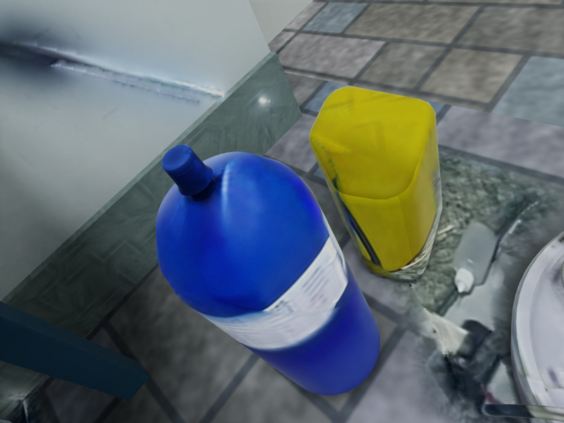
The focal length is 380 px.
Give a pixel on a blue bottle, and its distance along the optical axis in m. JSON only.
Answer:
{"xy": [226, 243], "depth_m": 0.200}

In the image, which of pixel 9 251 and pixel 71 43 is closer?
pixel 71 43

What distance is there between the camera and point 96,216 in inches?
19.82

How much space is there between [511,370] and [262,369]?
9.87 inches

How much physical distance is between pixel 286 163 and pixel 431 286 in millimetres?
301

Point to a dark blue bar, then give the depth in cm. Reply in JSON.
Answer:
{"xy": [100, 369], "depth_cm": 42.2}

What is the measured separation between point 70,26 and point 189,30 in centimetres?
14.2

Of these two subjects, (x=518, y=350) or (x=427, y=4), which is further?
(x=427, y=4)

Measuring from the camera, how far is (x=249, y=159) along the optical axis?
0.232 metres

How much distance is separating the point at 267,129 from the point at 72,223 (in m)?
0.325

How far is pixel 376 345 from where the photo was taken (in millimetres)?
377

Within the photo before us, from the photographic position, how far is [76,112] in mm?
443

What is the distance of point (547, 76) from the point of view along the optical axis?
528mm

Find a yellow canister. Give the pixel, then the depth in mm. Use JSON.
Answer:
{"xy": [364, 129], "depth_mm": 360}

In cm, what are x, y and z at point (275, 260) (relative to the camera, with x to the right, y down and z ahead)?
(-0.3, 2.7, 20.6)

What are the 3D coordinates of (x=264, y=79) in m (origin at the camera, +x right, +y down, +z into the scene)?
(-0.028, -0.205, 0.588)

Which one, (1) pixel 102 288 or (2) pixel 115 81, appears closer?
(2) pixel 115 81

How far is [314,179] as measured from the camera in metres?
0.576

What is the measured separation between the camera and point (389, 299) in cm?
42.6

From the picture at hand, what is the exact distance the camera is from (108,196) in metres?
0.511
